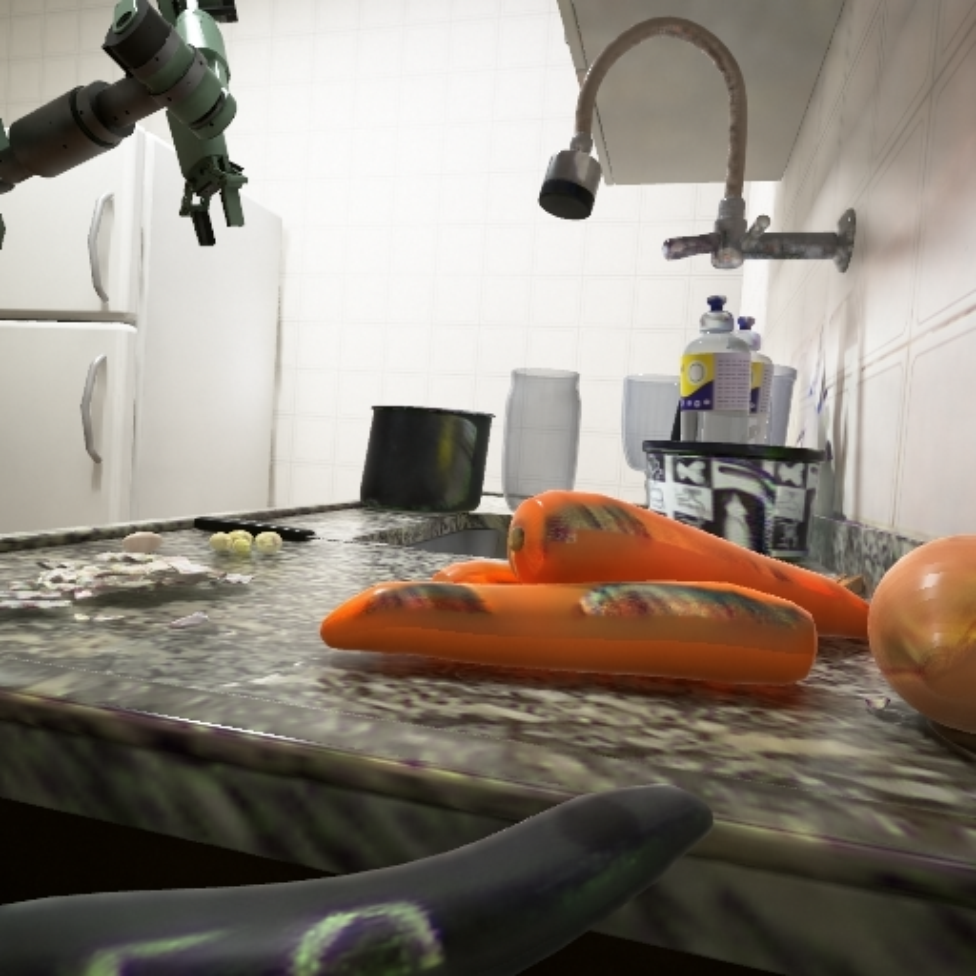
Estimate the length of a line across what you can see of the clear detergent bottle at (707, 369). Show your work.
Real size ≈ 6.0 cm
Endpoints: (681, 369), (750, 369)
Size in pixels = 750 − 681 = 69 px
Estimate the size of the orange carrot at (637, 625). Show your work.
Real size ≈ 16.4 cm
Endpoints: (341, 604), (817, 639)
Size in pixels = √((817 − 341)² + (639 − 604)²) = 477 px
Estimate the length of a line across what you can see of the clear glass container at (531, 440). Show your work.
Real size ≈ 9.9 cm
Endpoints: (503, 440), (579, 440)
Size in pixels = 579 − 503 = 76 px
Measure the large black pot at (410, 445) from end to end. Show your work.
Real size ≈ 14.7 cm
Endpoints: (366, 453), (485, 466)
Size in pixels = √((485 − 366)² + (466 − 453)²) = 120 px
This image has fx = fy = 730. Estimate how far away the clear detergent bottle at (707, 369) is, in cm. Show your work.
Depth = focal length × real size ÷ size in pixels = 730 × 6.0 ÷ 69 = 63.5 cm
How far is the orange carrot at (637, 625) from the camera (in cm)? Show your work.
Depth = focal length × real size ÷ size in pixels = 730 × 16.4 ÷ 477 = 25.1 cm
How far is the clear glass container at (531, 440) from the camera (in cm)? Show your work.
Depth = focal length × real size ÷ size in pixels = 730 × 9.9 ÷ 76 = 95.1 cm
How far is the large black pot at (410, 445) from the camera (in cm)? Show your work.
Depth = focal length × real size ÷ size in pixels = 730 × 14.7 ÷ 120 = 89.4 cm
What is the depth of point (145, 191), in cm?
176.8
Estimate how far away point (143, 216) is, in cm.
177.1
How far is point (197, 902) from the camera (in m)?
0.095
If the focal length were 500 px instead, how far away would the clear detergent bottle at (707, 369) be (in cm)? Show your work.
Depth = focal length × real size ÷ size in pixels = 500 × 6.0 ÷ 69 = 43.5 cm
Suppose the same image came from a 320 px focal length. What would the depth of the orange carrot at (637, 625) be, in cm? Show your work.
Depth = focal length × real size ÷ size in pixels = 320 × 16.4 ÷ 477 = 11.0 cm
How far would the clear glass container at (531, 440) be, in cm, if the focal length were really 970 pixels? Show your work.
Depth = focal length × real size ÷ size in pixels = 970 × 9.9 ÷ 76 = 126.4 cm
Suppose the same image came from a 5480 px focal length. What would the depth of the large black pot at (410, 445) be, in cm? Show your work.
Depth = focal length × real size ÷ size in pixels = 5480 × 14.7 ÷ 120 = 671.3 cm
